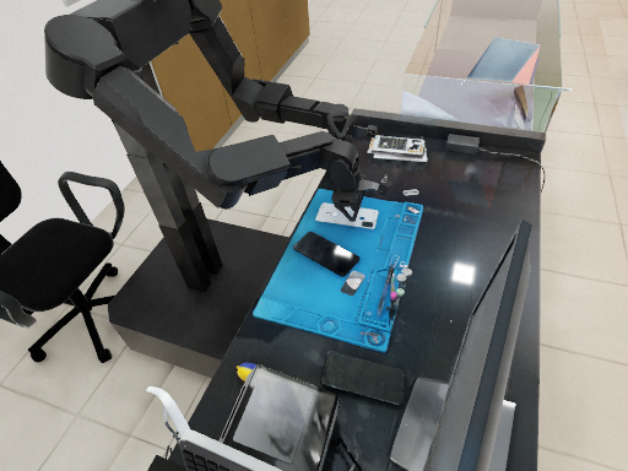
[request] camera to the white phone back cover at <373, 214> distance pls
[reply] 1.134 m
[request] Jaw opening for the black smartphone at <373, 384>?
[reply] 0.071 m
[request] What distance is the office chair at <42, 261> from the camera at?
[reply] 1.543 m
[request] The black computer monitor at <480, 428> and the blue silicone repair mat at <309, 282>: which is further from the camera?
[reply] the blue silicone repair mat
